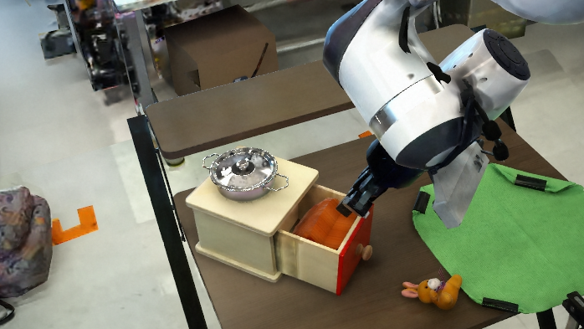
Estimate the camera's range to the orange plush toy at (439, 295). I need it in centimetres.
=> 98.4
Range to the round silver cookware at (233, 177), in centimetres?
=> 102.8
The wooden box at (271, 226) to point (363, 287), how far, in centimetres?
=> 17.0
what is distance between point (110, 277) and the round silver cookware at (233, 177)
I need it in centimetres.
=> 115.2
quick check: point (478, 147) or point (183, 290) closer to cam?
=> point (478, 147)
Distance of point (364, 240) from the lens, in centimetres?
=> 105.9
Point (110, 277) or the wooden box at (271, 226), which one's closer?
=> wooden box at (271, 226)
